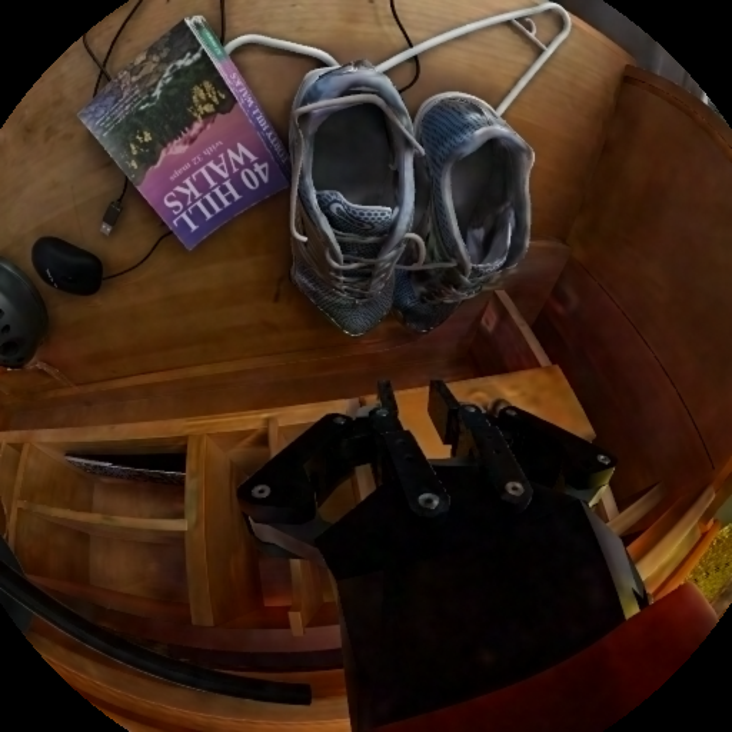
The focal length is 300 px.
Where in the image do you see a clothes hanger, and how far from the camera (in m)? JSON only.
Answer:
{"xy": [519, 87], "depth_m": 0.159}

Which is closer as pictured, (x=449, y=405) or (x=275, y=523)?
(x=275, y=523)

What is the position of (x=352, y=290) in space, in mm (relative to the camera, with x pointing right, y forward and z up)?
(-12, 250, 64)

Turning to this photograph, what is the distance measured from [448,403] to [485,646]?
0.383 feet

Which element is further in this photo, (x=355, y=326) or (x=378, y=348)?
(x=378, y=348)

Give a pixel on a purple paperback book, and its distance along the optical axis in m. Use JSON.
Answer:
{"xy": [226, 149], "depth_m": 0.166}

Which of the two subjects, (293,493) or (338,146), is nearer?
(293,493)

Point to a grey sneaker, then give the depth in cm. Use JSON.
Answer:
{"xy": [353, 216], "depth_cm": 15.8}

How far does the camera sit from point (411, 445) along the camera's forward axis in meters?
0.10

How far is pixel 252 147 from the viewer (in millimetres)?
171

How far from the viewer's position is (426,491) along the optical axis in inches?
2.90

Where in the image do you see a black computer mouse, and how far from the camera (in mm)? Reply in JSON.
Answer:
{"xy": [63, 263], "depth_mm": 178}

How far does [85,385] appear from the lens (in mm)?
350

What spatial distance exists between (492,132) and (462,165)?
0.08m

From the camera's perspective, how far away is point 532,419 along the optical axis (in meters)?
0.12

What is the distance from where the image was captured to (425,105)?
16.3 cm

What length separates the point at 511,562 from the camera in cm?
3.6

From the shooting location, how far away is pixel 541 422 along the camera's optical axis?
0.11 meters

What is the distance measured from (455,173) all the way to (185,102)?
0.727 feet

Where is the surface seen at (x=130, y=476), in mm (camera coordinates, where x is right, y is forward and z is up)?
(-254, 239, -120)

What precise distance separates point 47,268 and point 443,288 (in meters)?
0.40
